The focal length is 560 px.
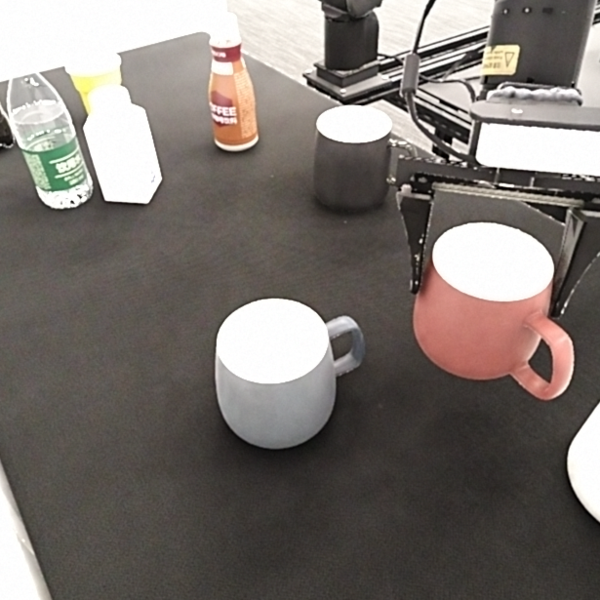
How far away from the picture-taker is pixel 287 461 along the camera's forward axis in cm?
42.6

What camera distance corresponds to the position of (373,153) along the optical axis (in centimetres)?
60.8

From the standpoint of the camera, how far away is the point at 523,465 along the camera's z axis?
41.9 centimetres

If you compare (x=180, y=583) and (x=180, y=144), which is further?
(x=180, y=144)

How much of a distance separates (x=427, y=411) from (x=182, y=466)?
19.9 cm

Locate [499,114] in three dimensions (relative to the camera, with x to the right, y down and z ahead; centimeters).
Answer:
(10.0, -9.4, 28.1)

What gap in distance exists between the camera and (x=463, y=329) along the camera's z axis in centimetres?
37.0

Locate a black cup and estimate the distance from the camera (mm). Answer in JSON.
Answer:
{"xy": [340, 180], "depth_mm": 627}

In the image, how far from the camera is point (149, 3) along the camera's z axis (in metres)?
1.053

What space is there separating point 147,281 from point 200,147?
275mm

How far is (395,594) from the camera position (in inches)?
14.05

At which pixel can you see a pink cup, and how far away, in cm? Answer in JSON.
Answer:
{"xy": [494, 273], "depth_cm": 43.7}

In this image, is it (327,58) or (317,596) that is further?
(327,58)

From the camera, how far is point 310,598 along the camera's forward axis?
0.356 m

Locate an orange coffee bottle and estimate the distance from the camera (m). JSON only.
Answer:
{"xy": [228, 115], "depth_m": 0.717}

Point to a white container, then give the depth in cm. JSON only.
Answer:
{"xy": [135, 181], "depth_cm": 65.9}

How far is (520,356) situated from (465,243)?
9.2 centimetres

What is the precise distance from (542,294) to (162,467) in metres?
0.300

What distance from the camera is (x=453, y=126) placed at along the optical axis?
96.2 cm

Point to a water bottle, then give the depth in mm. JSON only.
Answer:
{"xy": [47, 143], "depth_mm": 610}

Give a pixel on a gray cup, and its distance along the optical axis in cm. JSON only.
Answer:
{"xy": [291, 401], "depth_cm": 38.5}

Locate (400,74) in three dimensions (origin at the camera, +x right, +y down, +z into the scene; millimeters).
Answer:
(187, -419, 1036)

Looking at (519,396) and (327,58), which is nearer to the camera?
(519,396)
